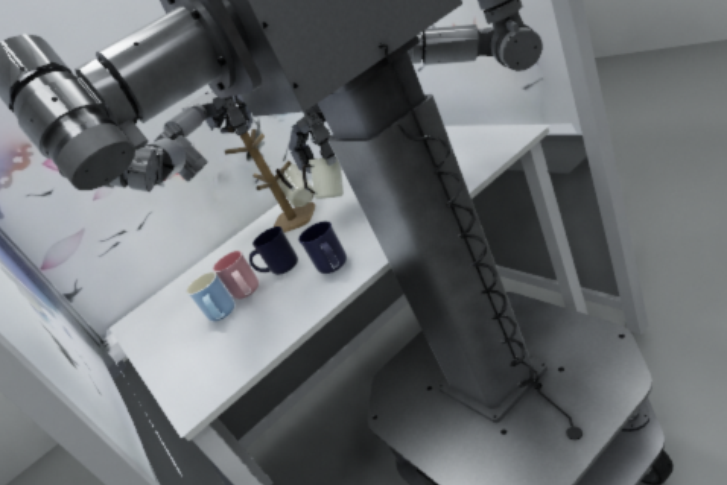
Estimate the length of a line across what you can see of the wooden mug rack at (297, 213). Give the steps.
Physical size ≈ 26.2 cm
Opposite edges: (244, 147), (303, 226)
Size in the image = √((303 - 244)² + (226 - 147)²) = 99 px
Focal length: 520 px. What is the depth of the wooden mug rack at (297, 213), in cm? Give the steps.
Depth = focal length × physical size / size in the image = 520 × 26.2 / 99 = 137.6 cm
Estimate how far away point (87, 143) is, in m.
0.573
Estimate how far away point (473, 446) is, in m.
1.030
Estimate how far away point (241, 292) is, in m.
1.238
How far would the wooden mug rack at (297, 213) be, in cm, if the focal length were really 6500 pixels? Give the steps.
Depth = focal length × physical size / size in the image = 6500 × 26.2 / 99 = 1720.2 cm
